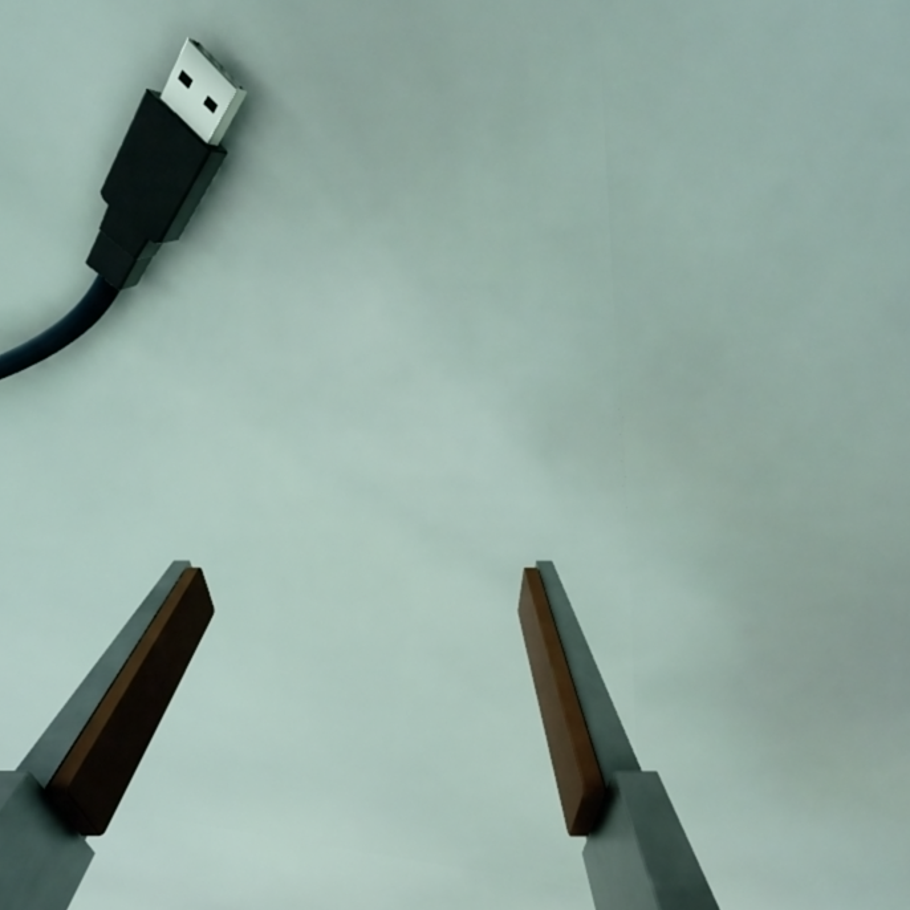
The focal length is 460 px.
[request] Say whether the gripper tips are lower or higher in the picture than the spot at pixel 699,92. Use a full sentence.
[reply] In the picture, the gripper tips appear lower than the spot at pixel 699,92.
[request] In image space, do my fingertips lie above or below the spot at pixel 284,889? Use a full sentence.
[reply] The fingertips appear above the spot at pixel 284,889 in the 2D image.
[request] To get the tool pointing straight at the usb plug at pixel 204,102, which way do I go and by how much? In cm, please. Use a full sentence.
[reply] Move the gripper 3.1 centimetres to the left and 9.8 centimetres up.
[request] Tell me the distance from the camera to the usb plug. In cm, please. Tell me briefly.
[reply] I'd say 9.4 centimetres.
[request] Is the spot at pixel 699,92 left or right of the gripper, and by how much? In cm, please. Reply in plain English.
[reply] 7.2 centimetres to the right to line up with the spot at pixel 699,92.
